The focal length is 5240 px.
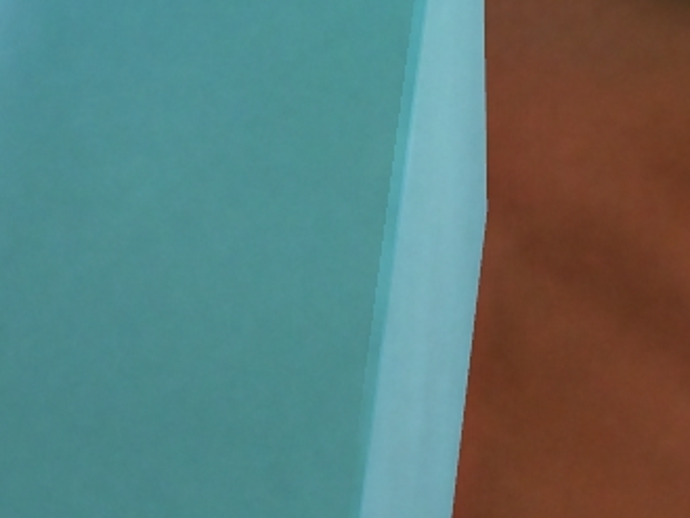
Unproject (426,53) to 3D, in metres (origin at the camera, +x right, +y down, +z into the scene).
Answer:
(0.008, -0.019, 0.480)

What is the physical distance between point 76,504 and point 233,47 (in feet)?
0.171

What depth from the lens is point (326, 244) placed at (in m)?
0.460

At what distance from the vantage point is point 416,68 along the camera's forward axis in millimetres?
473

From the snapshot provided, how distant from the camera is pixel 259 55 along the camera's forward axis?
0.474 metres

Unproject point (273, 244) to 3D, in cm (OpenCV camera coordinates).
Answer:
(-0.6, -0.1, 46.1)

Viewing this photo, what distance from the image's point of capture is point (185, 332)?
1.494ft

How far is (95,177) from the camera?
467 mm

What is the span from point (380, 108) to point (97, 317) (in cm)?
3.4

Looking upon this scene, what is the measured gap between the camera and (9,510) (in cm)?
44.5

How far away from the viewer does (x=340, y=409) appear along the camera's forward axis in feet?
1.474

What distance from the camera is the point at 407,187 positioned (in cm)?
46.9

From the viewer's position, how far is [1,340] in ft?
1.496

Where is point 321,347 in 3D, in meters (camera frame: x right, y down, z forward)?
(-0.002, 0.008, 0.453)

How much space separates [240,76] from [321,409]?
0.127 ft

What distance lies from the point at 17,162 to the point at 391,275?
36 mm

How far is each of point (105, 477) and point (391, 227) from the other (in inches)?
1.42
